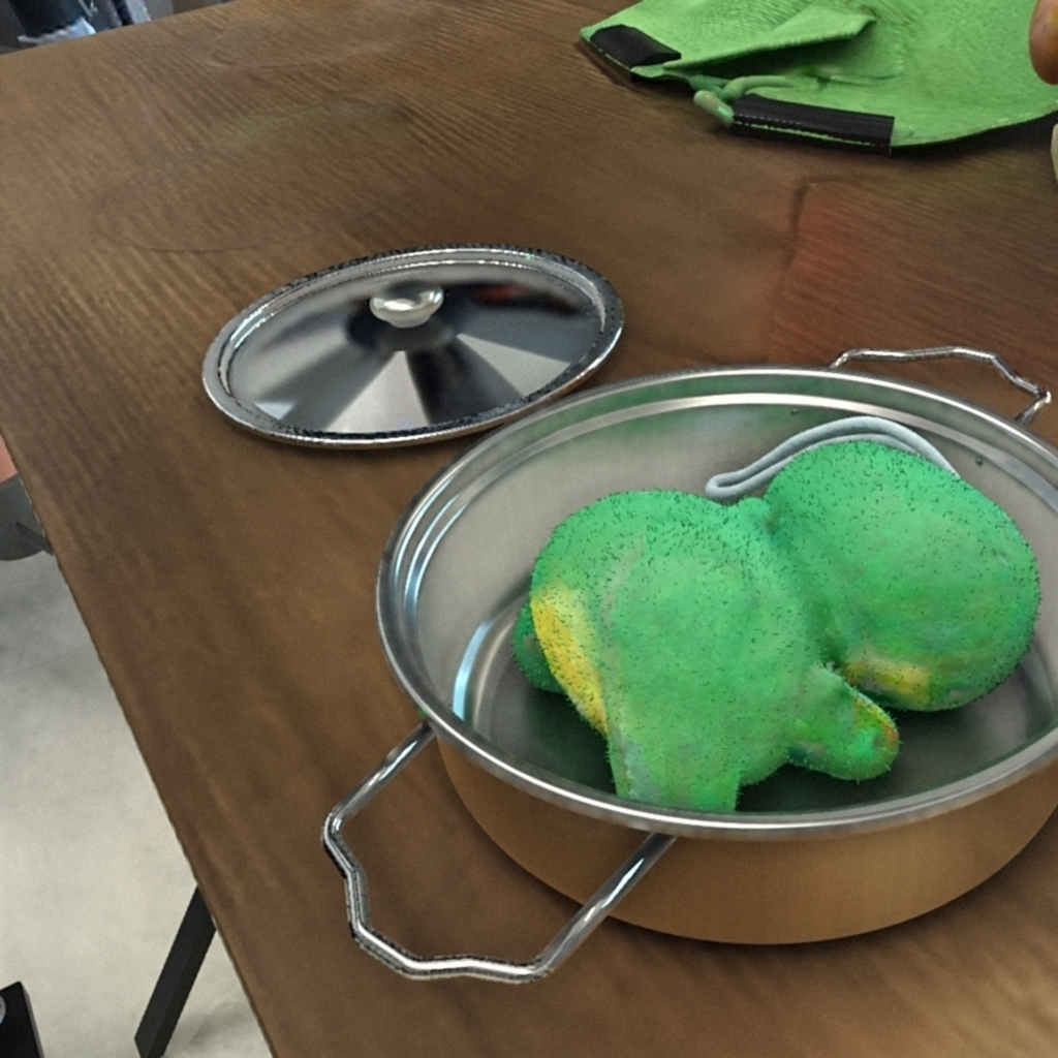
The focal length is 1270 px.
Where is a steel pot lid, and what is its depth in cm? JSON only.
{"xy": [290, 349], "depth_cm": 29.1}
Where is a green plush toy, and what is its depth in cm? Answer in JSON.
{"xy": [944, 614], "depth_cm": 15.9}
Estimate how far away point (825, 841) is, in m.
0.137
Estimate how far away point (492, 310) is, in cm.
29.1
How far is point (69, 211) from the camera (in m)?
0.401
